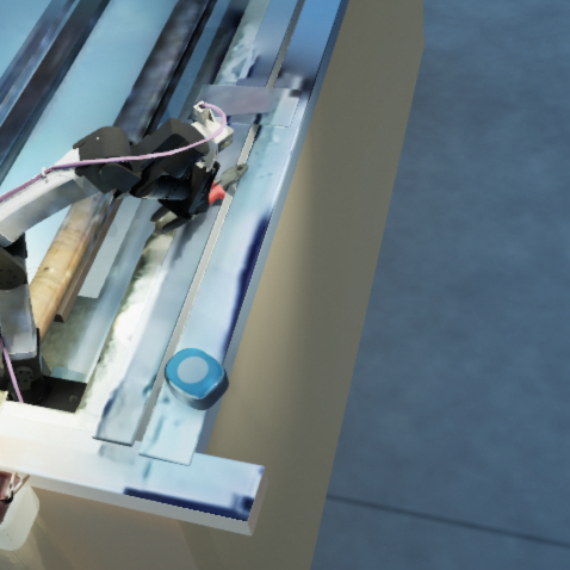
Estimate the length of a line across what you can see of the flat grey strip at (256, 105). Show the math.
True size ≈ 19.5 cm
Edge pixels: (195, 101), (296, 108)
Size in the image = √((296 − 195)² + (108 − 101)²) = 101 px
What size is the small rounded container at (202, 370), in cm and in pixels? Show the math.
True size ≈ 8.9 cm
Edge pixels: (173, 355), (218, 400)
Size in the image = √((218 − 173)² + (400 − 355)²) = 64 px
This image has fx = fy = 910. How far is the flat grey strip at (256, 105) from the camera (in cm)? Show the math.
Distance = focal length × true size / size in the image = 910 × 19.5 / 101 = 175.7 cm
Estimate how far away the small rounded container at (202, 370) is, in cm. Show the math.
Distance = focal length × true size / size in the image = 910 × 8.9 / 64 = 126.5 cm
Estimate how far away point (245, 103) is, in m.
1.688
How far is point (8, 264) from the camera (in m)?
1.353
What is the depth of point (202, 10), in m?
2.477
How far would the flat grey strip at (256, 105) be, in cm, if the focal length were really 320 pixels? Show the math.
Distance = focal length × true size / size in the image = 320 × 19.5 / 101 = 61.8 cm
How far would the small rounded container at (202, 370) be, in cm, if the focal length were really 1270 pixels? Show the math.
Distance = focal length × true size / size in the image = 1270 × 8.9 / 64 = 176.6 cm
